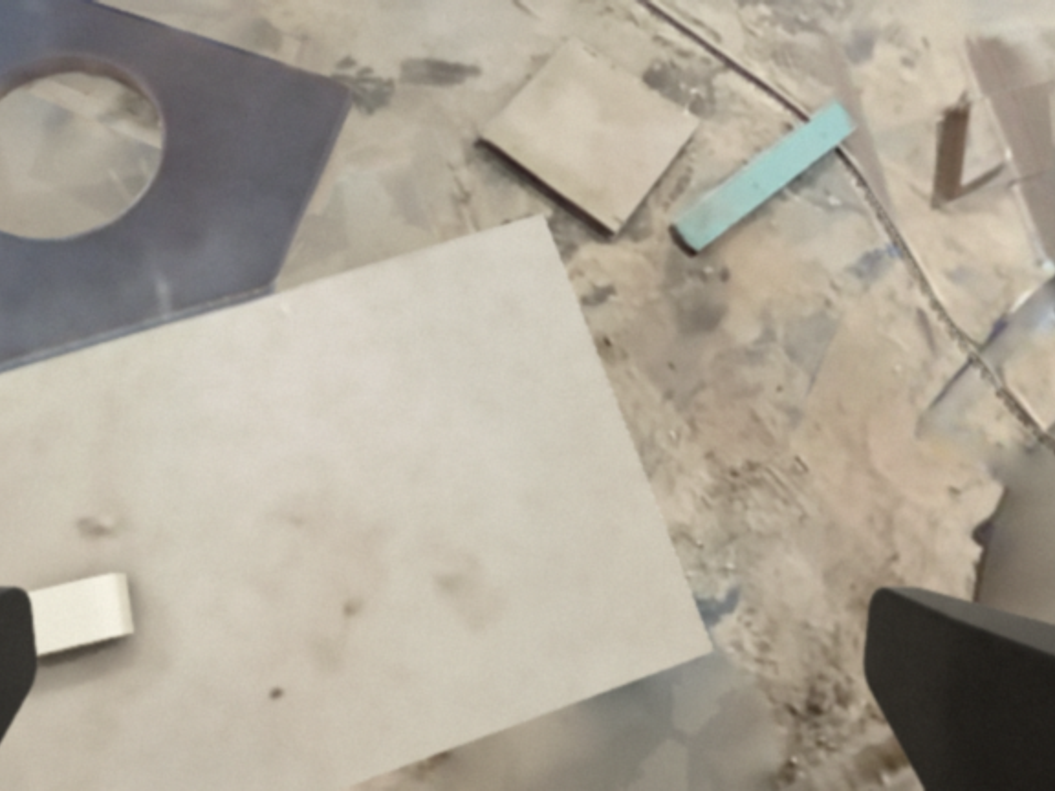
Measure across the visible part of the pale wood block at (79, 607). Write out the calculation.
Actual size ~ 2.3 cm
Edges: (73, 582), (88, 644)
Size in pixels = sqrt((88 - 73)**2 + (644 - 582)**2) = 64 px
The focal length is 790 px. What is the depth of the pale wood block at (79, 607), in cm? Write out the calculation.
Depth = focal length * actual size / size in pixels = 790 * 2.3 / 64 = 28.4 cm
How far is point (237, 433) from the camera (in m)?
0.334
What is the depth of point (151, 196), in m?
0.375
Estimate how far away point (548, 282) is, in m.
0.356
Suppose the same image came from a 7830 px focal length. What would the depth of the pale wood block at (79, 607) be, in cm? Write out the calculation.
Depth = focal length * actual size / size in pixels = 7830 * 2.3 / 64 = 281.4 cm
